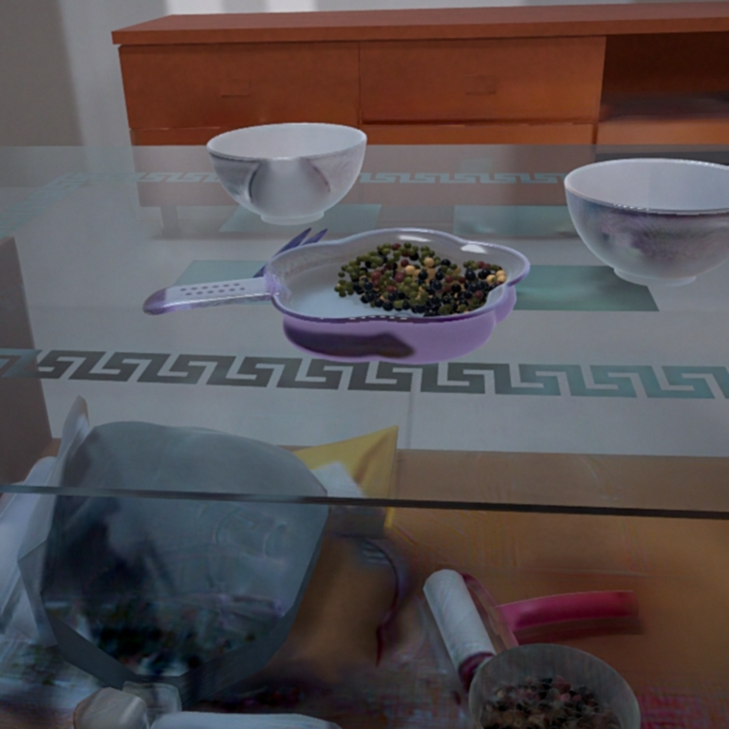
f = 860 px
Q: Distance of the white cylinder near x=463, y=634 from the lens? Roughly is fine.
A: roughly 68 cm
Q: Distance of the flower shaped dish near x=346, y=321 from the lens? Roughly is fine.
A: roughly 42 cm
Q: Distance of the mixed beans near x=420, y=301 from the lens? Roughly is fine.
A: roughly 48 cm
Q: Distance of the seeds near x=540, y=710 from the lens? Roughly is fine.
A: roughly 62 cm
